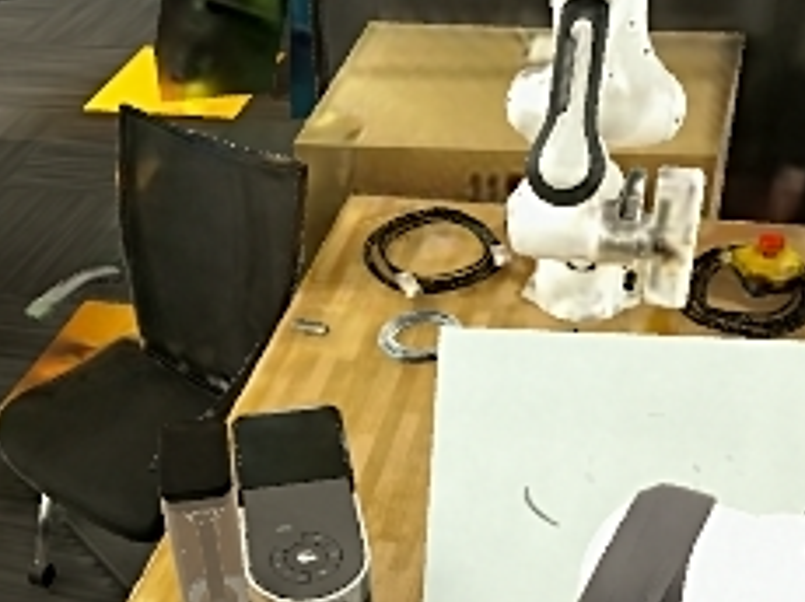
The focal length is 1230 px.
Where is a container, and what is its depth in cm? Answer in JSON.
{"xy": [201, 442], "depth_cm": 131.5}
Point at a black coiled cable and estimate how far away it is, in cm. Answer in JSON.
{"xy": [442, 211], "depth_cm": 227.2}
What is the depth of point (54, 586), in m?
2.66
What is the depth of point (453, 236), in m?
2.22
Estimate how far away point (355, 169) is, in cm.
239.7
